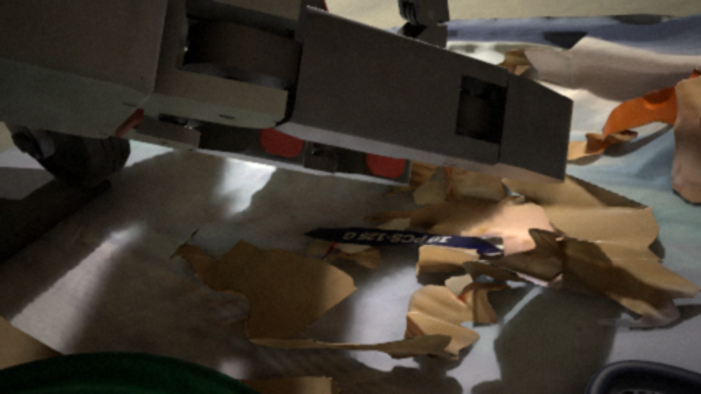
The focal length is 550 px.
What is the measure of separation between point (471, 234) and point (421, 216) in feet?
0.134

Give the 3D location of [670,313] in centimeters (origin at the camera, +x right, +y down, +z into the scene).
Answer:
(13.2, 4.8, 22.8)

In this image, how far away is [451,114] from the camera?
0.698 feet

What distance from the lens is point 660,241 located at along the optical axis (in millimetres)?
268

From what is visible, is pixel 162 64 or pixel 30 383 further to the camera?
pixel 30 383

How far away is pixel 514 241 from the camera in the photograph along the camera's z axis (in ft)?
0.979

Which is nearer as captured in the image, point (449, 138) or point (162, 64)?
point (162, 64)

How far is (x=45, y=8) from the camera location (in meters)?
0.143

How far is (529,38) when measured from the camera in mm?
504

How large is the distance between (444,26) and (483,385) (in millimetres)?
341

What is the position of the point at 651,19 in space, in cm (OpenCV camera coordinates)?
(25.5, -15.0, 46.8)

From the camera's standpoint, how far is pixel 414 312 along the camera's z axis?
260 mm

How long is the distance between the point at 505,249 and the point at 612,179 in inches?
3.24

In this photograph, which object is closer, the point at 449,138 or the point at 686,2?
the point at 449,138

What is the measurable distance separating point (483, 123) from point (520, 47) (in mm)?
308

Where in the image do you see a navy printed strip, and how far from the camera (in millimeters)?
(342,234), 348 millimeters

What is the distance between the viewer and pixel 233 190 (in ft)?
1.500

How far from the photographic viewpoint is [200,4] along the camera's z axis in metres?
0.179
